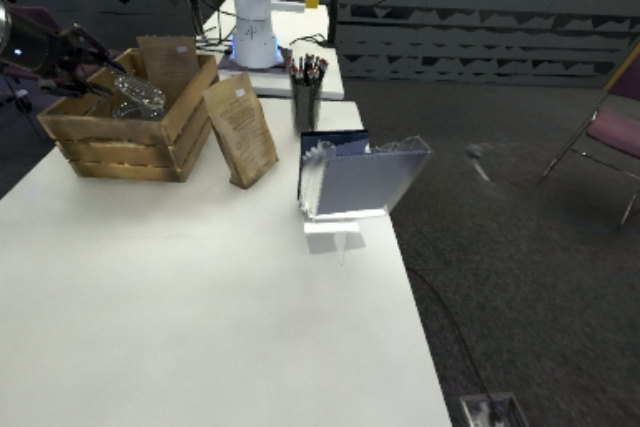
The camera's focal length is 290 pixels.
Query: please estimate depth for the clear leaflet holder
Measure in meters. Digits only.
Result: 0.540
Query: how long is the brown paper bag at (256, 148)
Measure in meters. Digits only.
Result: 0.204
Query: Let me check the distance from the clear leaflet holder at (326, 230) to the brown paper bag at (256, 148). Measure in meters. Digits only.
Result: 0.227
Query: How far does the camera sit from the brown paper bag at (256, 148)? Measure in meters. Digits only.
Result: 0.600
